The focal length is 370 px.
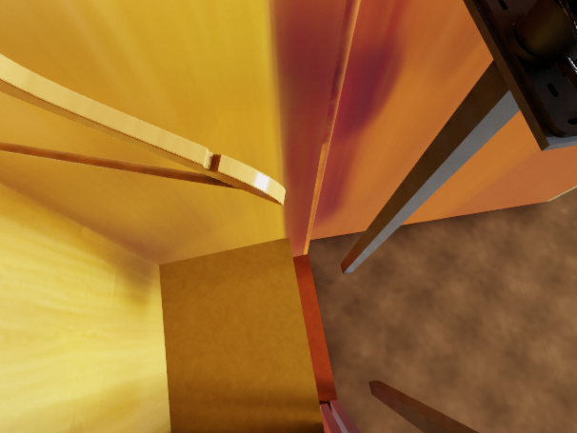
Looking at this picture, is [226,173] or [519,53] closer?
[226,173]

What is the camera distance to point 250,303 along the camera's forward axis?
4.240 feet

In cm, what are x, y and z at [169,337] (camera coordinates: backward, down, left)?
(-126.0, 38.3, 40.3)

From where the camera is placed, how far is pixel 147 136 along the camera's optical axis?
244mm

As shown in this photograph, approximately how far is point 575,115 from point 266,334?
1.082 metres

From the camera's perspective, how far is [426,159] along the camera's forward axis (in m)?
0.648

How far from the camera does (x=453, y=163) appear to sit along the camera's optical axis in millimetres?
602

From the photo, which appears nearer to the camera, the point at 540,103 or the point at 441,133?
the point at 540,103

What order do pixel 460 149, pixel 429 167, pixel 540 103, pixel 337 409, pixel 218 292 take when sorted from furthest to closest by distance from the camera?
pixel 337 409 → pixel 218 292 → pixel 429 167 → pixel 460 149 → pixel 540 103

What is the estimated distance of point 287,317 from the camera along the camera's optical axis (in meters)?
1.282

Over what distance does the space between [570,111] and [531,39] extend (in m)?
0.075

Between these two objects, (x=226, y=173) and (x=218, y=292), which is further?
(x=218, y=292)

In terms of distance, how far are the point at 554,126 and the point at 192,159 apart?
0.319m

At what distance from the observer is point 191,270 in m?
1.319

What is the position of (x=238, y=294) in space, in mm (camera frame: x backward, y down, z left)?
(-1299, 251, 181)

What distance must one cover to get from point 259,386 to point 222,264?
0.394 metres

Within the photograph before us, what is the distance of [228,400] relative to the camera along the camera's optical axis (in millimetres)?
1215

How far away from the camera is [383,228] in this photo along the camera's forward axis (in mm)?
981

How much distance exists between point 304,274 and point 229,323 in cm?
51.7

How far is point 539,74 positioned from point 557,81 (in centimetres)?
1.6

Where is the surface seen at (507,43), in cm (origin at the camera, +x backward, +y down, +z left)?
(-37.3, -17.7, -21.7)

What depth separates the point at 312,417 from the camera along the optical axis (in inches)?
47.54

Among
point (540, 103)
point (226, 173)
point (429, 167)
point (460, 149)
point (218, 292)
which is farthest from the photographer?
point (218, 292)
